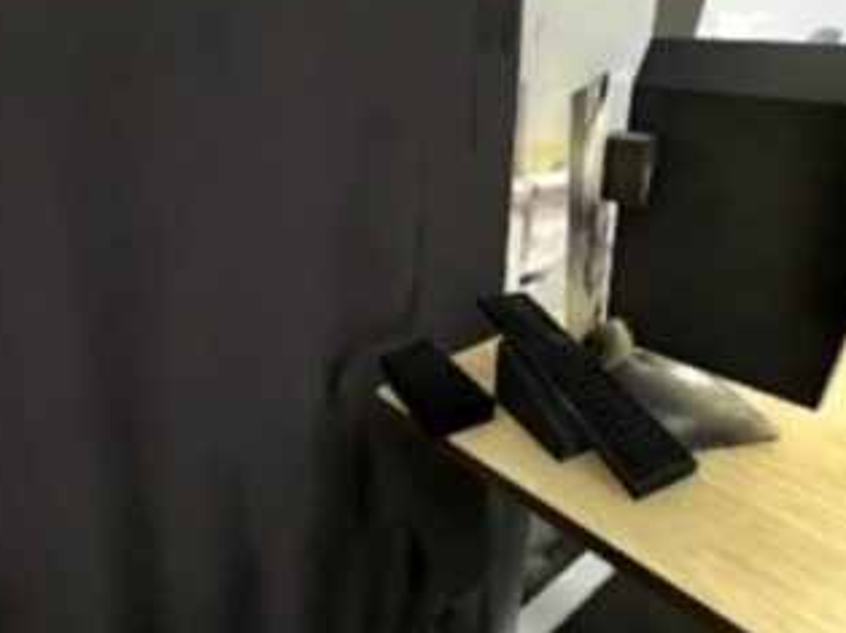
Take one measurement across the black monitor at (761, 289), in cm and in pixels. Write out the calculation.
Physical size ≈ 41.8 cm
Edges: (755, 444), (771, 40)
Size in the image = √((771 − 755)² + (444 − 40)²) = 404 px
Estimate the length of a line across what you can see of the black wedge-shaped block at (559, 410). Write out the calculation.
Physical size ≈ 12.3 cm
Edges: (533, 437), (603, 366)
Size in the image = √((603 − 533)² + (437 − 366)²) = 100 px
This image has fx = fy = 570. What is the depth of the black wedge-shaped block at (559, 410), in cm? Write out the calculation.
Depth = focal length × physical size ÷ size in the image = 570 × 12.3 ÷ 100 = 70.1 cm
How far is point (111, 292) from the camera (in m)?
0.547
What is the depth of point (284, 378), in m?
0.726
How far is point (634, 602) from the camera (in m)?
1.451
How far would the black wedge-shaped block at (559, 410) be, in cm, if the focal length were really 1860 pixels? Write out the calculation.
Depth = focal length × physical size ÷ size in the image = 1860 × 12.3 ÷ 100 = 228.8 cm
